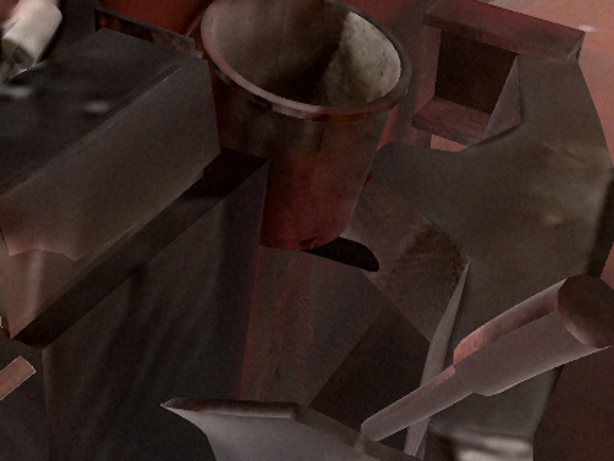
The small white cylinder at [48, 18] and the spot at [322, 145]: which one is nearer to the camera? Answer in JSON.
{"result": "small white cylinder at [48, 18]"}

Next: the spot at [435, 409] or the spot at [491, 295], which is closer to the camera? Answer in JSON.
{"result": "spot at [435, 409]"}

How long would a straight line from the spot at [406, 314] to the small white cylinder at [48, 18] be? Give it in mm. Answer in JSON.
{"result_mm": 375}

